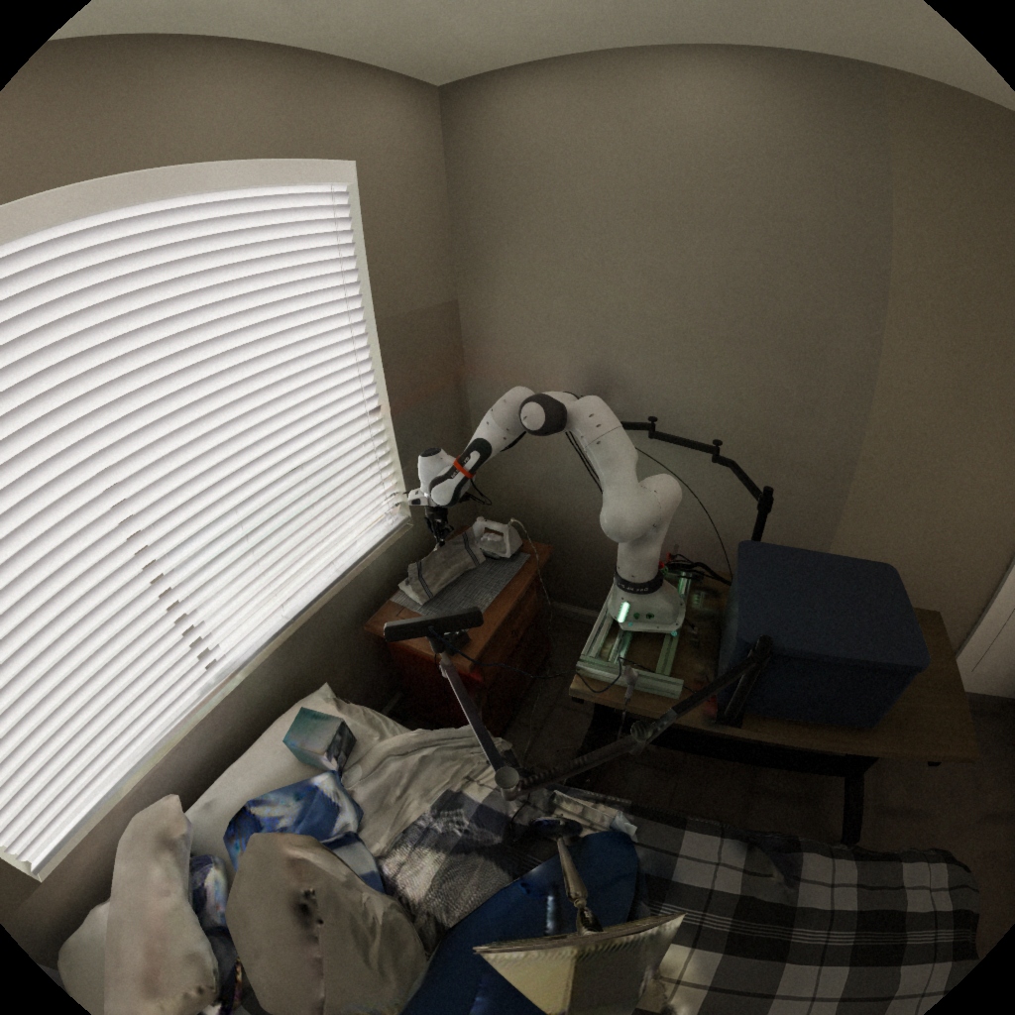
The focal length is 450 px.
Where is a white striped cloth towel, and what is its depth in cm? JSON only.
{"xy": [443, 573], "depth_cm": 158.3}
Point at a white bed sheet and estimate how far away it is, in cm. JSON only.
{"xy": [385, 803], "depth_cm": 86.9}
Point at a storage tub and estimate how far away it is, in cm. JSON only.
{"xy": [820, 605], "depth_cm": 85.0}
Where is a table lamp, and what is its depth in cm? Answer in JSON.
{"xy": [631, 950], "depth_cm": 38.5}
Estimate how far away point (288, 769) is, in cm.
92.9
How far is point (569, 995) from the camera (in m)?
0.346
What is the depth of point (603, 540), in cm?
195.7
